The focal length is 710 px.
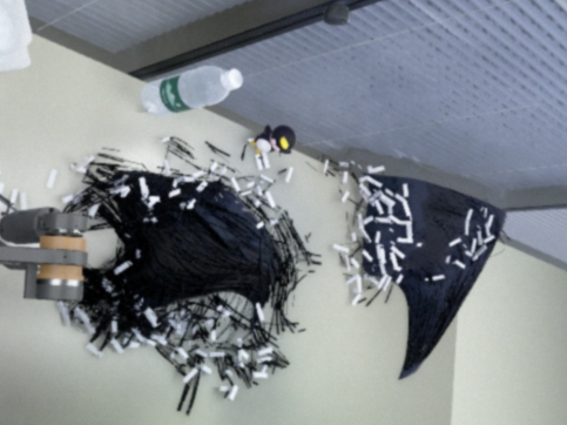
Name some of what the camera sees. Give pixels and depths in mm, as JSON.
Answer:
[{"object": "clear plastic water bottle", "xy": [182, 88], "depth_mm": 1177}, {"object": "penguin figurine", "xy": [265, 141], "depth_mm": 1442}]

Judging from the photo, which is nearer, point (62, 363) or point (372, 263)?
point (62, 363)

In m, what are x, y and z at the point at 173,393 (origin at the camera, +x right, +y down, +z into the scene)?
(-0.201, 0.329, 1.280)

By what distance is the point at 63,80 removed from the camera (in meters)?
1.15

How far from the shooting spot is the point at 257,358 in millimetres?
1443

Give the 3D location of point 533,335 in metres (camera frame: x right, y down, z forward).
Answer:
(0.808, 0.397, 2.367)

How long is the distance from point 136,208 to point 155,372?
297 millimetres

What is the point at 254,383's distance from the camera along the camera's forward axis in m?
1.39

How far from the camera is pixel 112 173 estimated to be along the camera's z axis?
46.31 inches

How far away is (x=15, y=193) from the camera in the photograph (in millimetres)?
1073

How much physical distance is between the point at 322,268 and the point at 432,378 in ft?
1.75

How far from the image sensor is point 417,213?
1735mm

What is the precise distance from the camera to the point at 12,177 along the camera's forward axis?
3.527 feet

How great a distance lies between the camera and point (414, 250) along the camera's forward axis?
68.29 inches

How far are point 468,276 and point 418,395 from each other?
33.2 centimetres

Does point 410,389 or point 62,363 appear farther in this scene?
point 410,389

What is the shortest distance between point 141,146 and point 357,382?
78.9 centimetres

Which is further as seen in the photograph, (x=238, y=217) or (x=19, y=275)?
(x=238, y=217)
